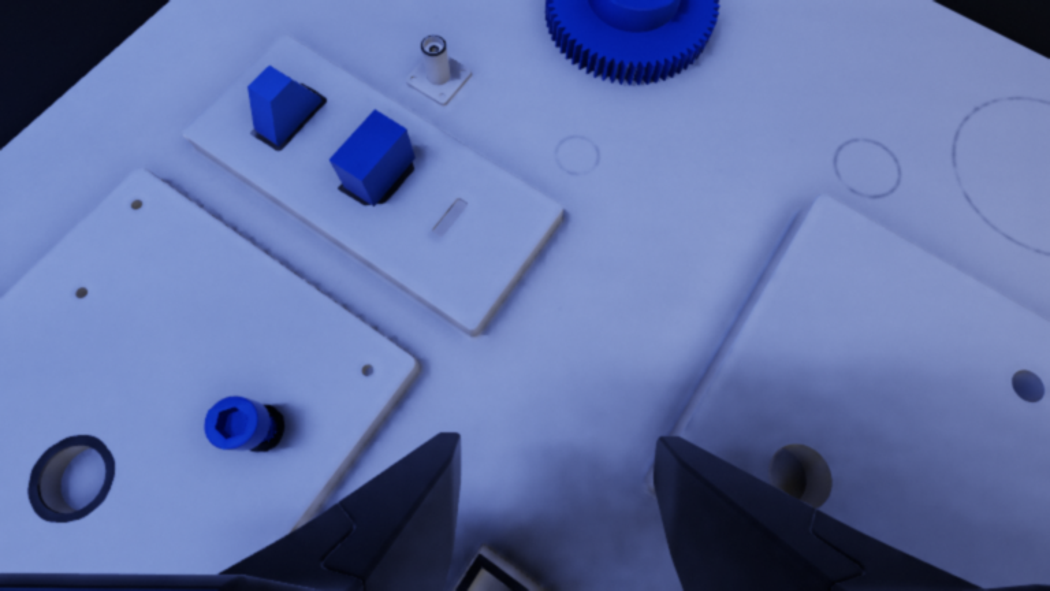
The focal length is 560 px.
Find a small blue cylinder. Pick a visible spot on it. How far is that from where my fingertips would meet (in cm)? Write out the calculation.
Where the fingertips would meet: pixel (557, 461), depth ≈ 10.9 cm
Small blue cylinder: pixel (229, 420), depth ≈ 14.1 cm
Ahead = object depth - fingertip depth = 14.1 - 10.9 = 3.2 cm
Right of the fingertips ≈ -8.1 cm
Down from the fingertips ≈ -0.1 cm
Straight-line distance = sqrt(ahead^2 + right^2 + down^2) = sqrt(3.2^2 + (-8.1)^2 + (-0.1)^2) = 8.7 cm
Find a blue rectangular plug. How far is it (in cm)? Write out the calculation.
Pixel: (365, 148)
Edges: (346, 188), (400, 125)
Size in pixels = sqrt((400 - 346)^2 + (188 - 125)^2) = 83 px
Actual size ≈ 2.6 cm
Depth = focal length * actual size / size in pixels = 560 * 2.6 / 83 = 17.5 cm
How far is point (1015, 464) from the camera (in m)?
0.15
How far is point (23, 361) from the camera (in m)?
0.16
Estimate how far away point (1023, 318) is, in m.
0.17
